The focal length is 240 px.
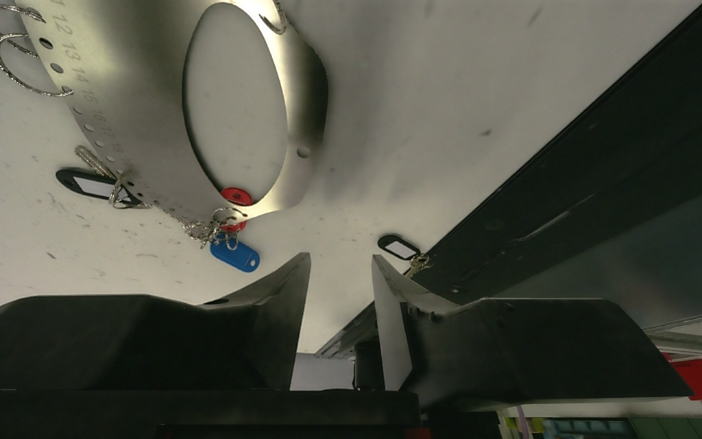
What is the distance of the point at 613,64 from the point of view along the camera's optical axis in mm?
109

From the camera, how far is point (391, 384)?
0.096 metres

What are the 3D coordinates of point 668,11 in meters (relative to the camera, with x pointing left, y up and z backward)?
(-0.123, 0.081, -0.095)

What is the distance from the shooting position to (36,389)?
29 millimetres

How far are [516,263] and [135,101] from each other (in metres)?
0.314

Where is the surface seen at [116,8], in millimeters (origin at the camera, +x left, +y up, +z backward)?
(86, 78, -90)

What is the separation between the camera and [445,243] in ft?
0.715

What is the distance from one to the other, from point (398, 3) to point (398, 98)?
3.6 centimetres

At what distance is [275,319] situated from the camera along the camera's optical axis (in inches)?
3.37

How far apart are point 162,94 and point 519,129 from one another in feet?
0.597

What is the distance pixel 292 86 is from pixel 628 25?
141mm

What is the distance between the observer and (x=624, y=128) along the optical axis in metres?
0.130

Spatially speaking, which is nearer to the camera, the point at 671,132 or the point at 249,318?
the point at 249,318

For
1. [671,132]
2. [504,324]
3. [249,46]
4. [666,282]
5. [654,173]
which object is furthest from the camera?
[666,282]

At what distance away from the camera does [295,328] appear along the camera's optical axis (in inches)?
4.59

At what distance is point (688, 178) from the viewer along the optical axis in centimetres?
15.7

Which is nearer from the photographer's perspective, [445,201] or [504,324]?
[504,324]
